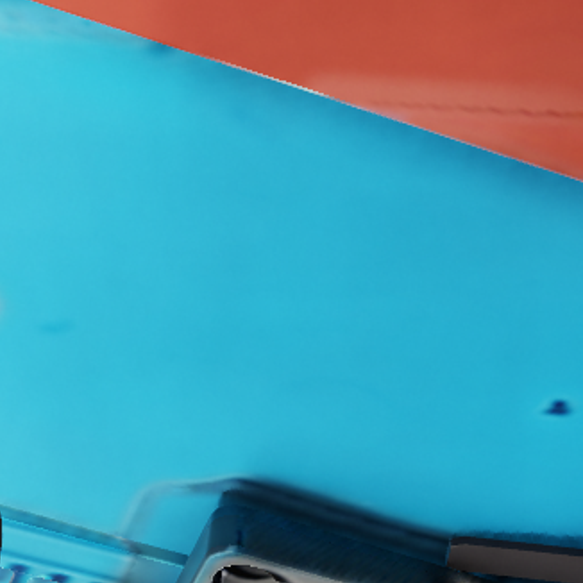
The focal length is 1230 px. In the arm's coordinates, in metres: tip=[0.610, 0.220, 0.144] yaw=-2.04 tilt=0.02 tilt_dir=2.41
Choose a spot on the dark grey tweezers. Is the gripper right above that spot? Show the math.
Dark grey tweezers: at (485, 557)
Spot straight below the gripper: (396, 158)
Offset right in the image: about 0.014 m
Offset up in the image: about -0.074 m
Image right, in the arm's axes = (cos(yaw), sin(yaw)) = (cos(-2.04), sin(-2.04)) = (-0.452, -0.892)
Image up, in the arm's axes = (-sin(yaw), cos(yaw)) = (0.892, -0.452)
Move = offset right * image right + offset up * image up = 0.014 * (-0.452, -0.892) + (-0.074) * (0.892, -0.452) = (-0.072, 0.021) m
Goal = tip + move = (0.610, 0.220) + (-0.072, 0.021) = (0.538, 0.241) m
Length of the move = sqrt((-0.072)^2 + 0.021^2) = 0.075 m
Lined up (within 0.02 m)? 0.075 >= 0.02, so no
